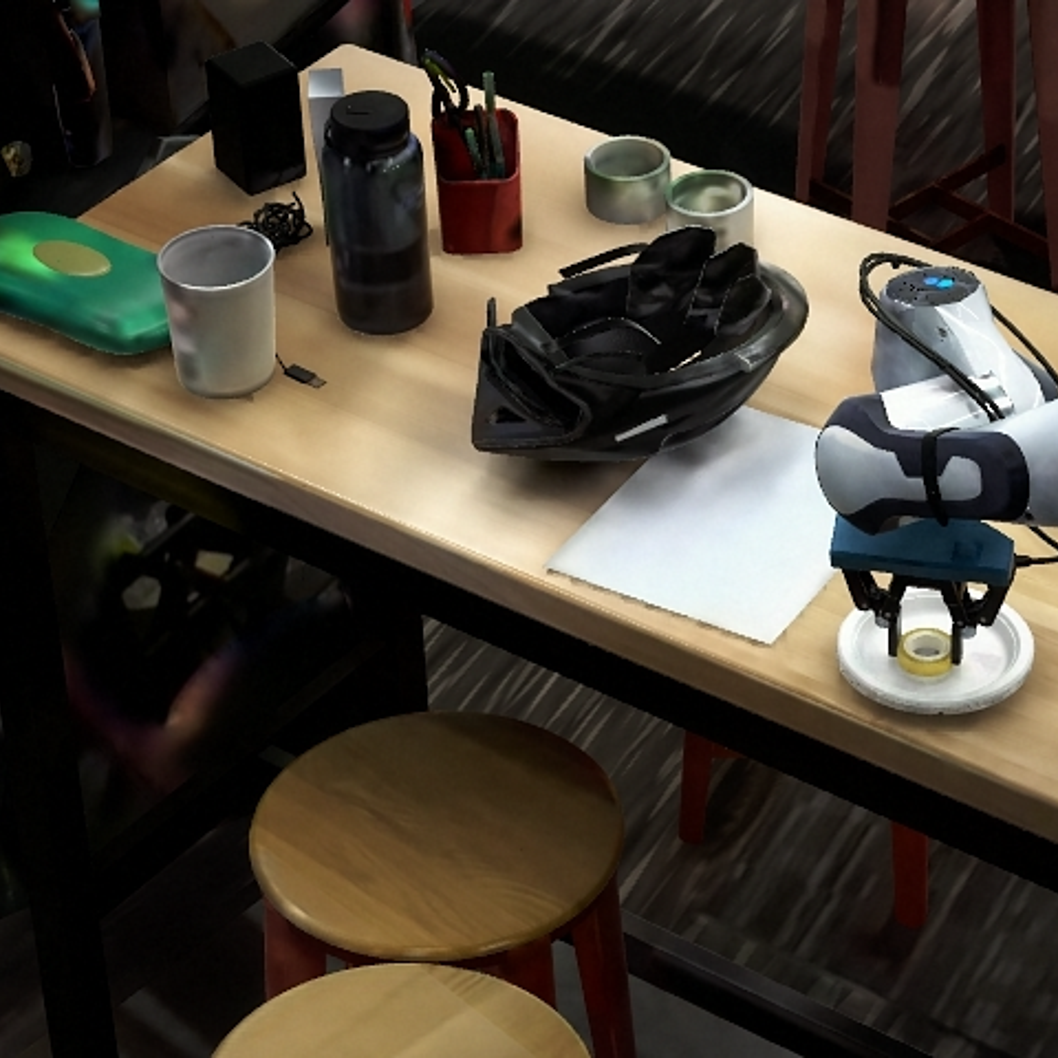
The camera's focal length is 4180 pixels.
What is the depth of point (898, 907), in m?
4.436
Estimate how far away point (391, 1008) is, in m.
3.469
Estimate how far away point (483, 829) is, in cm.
364.8
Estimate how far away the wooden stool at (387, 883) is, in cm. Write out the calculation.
True span ≈ 31.0 cm
Edge pixels: (257, 883), (617, 883)
Span in the image = 617 - 257 = 360 px
Depth = focal length · true span / span in the image = 4180 · 31.0 / 360 = 359.9 cm
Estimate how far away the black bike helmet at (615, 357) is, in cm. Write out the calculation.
True span ≈ 29.9 cm
Edge pixels: (473, 405), (806, 295)
Span in the image = √((806 - 473)² + (405 - 295)²) = 351 px
Depth = focal length · true span / span in the image = 4180 · 29.9 / 351 = 356.1 cm
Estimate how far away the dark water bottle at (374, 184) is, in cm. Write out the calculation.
True span ≈ 22.2 cm
Edge pixels: (366, 90), (387, 336)
Span in the image = √((387 - 366)² + (336 - 90)²) = 247 px
Depth = focal length · true span / span in the image = 4180 · 22.2 / 247 = 375.7 cm
